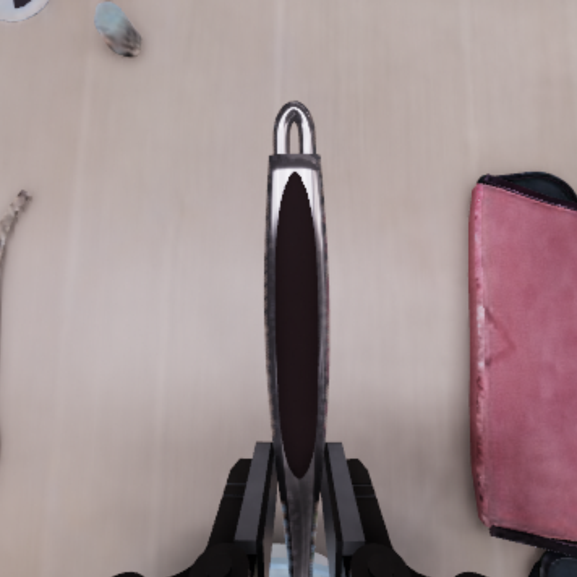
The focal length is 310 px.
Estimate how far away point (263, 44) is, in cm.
30.4
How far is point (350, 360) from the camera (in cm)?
27.2
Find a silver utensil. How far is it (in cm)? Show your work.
Location: (286, 281)
Edges: (265, 361), (329, 361)
Apparent size = 329 - 265 = 64 px
Physical size ≈ 1.8 cm
Depth = focal length · physical size / apparent size = 310 · 1.8 / 64 = 8.7 cm
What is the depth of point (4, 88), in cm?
29.5
